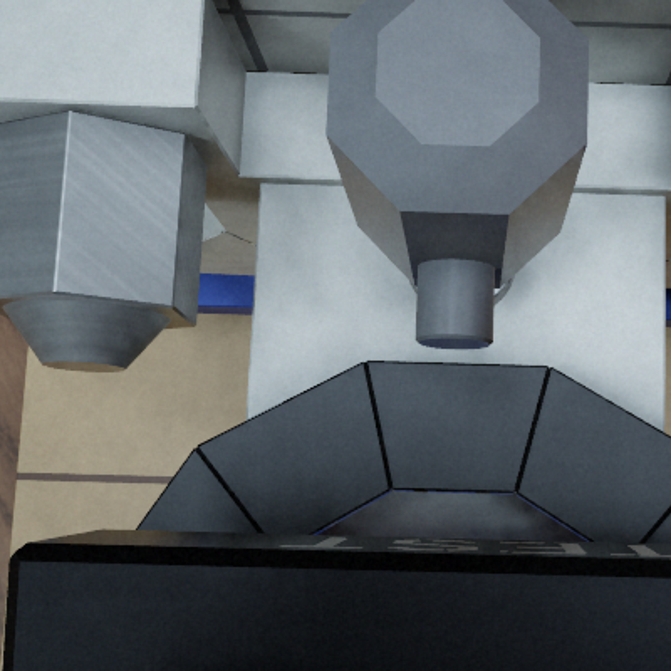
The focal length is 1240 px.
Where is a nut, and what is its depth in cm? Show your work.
Pixel: (138, 192)
Edges: (77, 370), (102, 115)
Span in the image = √((102 − 77)² + (370 − 115)²) = 256 px
True span ≈ 2.8 cm
Depth = focal length × true span / span in the image = 1240 × 2.8 / 256 = 13.6 cm
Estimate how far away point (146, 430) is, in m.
0.259
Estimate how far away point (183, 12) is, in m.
0.132
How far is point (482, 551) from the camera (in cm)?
11.3
